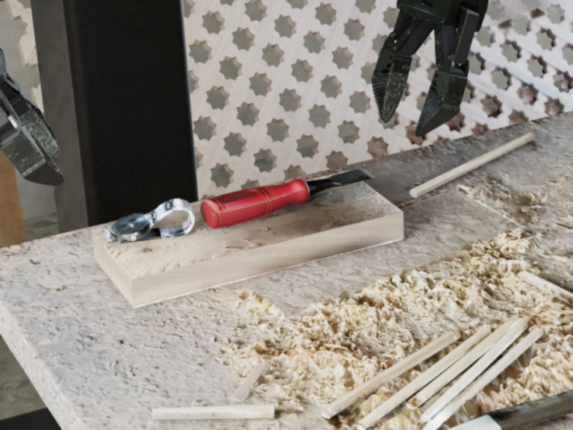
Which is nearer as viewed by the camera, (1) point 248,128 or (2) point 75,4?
(2) point 75,4

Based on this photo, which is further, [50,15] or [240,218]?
[50,15]

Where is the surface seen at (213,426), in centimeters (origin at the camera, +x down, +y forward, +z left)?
(18.3, 149.1, 6.3)

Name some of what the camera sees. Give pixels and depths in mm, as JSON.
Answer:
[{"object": "wristwatch", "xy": [140, 226], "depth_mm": 1730}, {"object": "short stick", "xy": [187, 413], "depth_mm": 1497}, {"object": "pale wooden stick", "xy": [495, 151], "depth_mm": 1947}]

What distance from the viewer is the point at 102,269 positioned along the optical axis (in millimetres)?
1761

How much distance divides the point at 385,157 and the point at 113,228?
377 mm

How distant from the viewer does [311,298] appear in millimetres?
1684

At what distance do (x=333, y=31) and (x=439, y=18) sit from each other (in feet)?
5.307

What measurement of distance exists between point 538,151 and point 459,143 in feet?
0.306

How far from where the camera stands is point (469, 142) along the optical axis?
1997 millimetres

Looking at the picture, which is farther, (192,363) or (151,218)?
(151,218)

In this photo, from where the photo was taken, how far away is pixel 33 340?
1.640 metres

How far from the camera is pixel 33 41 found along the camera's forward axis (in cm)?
313.3

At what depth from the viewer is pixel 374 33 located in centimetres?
343.6

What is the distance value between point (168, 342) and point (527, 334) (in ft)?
1.098

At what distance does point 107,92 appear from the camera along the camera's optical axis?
2098 mm

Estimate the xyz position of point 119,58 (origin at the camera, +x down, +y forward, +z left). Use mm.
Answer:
(-190, 2087, 203)

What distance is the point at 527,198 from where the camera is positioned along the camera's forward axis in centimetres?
185.7
